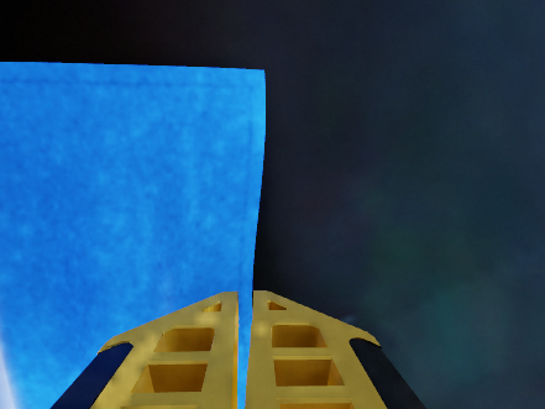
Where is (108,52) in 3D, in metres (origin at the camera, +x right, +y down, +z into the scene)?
(-0.048, -0.045, 0.091)

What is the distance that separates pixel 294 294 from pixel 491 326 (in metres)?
0.071

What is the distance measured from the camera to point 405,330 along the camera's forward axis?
0.113m

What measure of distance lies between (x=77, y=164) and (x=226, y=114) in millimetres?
47

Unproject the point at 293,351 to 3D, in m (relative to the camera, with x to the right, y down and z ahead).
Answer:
(0.004, 0.027, 0.060)

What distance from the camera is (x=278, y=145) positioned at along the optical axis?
9.9cm

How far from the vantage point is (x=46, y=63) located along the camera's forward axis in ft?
0.290

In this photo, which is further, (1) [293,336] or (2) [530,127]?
(2) [530,127]

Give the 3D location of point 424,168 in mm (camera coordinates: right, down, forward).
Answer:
(49, -12, 104)

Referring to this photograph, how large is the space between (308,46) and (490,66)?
5.7 cm

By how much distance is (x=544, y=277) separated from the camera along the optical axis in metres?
0.113

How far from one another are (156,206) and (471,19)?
0.111m

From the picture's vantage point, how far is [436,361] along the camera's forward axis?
0.116 meters

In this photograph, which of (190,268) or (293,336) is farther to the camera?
(190,268)

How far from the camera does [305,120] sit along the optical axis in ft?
0.323

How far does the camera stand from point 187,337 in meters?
0.070

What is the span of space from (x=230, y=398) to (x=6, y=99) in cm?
10.0

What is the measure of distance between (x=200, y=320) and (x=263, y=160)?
0.167ft

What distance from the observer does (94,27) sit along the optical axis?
9.0 cm

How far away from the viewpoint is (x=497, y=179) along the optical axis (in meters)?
0.106

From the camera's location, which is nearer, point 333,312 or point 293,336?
point 293,336
